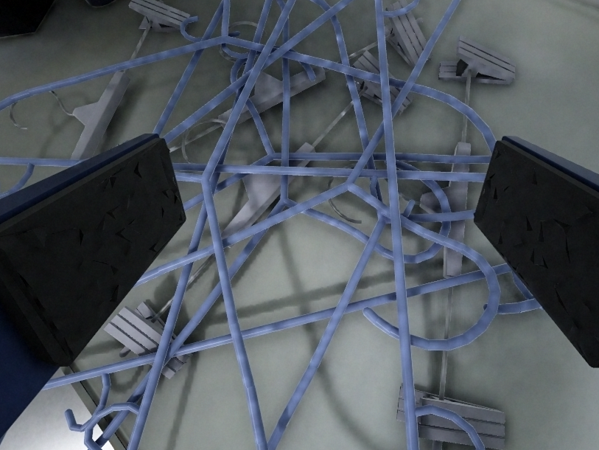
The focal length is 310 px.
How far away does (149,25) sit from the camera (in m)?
0.328

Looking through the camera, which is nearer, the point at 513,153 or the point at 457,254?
the point at 513,153

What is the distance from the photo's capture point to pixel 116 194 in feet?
0.219

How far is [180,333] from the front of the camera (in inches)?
7.74

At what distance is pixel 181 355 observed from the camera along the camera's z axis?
21.0 cm

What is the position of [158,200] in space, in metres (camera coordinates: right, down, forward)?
(-0.035, -0.006, 0.082)

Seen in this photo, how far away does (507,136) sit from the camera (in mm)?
76

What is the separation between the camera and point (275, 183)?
0.752 ft

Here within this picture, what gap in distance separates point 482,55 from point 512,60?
30mm

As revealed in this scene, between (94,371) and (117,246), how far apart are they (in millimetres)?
187

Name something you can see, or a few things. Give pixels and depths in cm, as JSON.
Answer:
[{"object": "light grey clip assembly", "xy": [135, 336], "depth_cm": 20.8}]

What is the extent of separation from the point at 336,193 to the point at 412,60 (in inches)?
5.98

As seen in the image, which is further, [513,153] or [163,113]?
[163,113]

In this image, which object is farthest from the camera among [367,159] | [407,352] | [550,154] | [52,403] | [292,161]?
[52,403]

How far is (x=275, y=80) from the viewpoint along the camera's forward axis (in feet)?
0.859

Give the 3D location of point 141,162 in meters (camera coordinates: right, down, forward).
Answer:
(-0.036, -0.014, 0.075)

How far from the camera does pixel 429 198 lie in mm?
198

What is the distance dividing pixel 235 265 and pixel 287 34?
0.200 meters
